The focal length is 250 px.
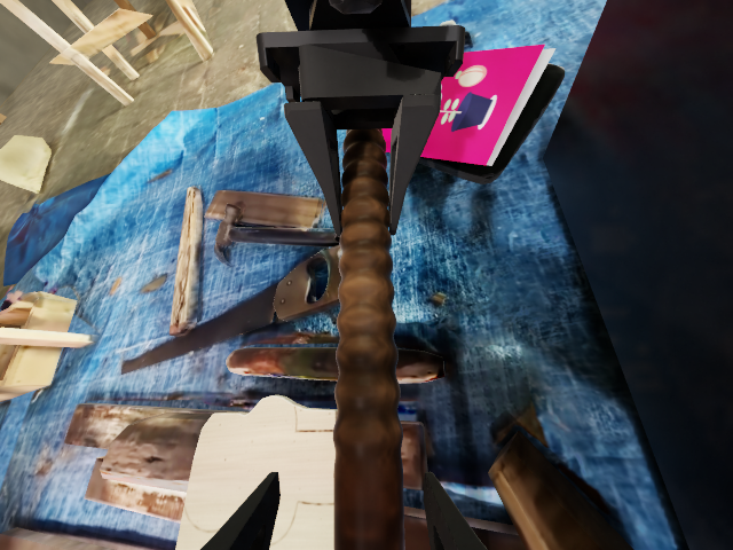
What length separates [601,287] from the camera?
249 mm

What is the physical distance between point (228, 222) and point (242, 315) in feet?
0.630

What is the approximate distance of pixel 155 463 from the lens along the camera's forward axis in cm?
32.9

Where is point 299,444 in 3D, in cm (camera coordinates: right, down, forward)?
(-7.4, 18.7, 27.7)

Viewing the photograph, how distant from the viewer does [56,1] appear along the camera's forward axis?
91.8cm

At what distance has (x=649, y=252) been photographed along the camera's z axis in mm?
188

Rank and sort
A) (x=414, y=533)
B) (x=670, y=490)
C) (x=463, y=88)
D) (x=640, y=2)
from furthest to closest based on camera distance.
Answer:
(x=463, y=88), (x=414, y=533), (x=670, y=490), (x=640, y=2)

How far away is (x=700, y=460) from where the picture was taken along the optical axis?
0.555 feet

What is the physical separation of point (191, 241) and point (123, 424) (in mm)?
337

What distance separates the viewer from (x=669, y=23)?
0.153 metres

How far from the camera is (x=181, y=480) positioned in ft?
1.013

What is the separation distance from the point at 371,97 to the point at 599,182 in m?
0.240

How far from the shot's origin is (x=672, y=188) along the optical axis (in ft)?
0.539

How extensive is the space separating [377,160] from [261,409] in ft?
1.002

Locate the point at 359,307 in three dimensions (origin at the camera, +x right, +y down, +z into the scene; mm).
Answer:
(-4, 17, 132)

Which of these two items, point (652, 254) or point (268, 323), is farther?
point (268, 323)

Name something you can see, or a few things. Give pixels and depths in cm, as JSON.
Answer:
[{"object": "small wood block", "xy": [550, 501], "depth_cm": 20.7}, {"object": "rounded wooden stick", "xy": [294, 362], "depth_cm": 33.2}, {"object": "sickle", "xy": [360, 362], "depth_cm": 12.0}]

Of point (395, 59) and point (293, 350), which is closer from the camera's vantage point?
point (395, 59)
